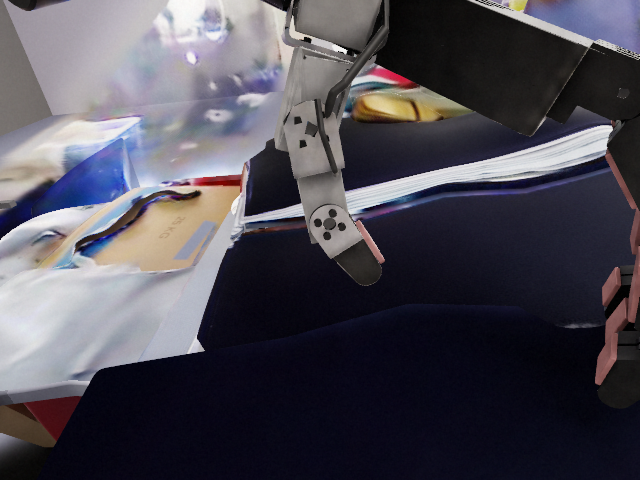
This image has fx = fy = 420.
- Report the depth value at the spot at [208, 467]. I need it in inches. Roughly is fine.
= 9
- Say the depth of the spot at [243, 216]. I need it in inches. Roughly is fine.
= 20
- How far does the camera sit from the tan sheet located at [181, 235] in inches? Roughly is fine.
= 36
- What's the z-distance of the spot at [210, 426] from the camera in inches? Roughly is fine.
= 10
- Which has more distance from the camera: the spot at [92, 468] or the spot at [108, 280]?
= spot at [108, 280]
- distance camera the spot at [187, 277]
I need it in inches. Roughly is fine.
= 29
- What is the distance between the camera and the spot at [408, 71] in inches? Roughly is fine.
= 8
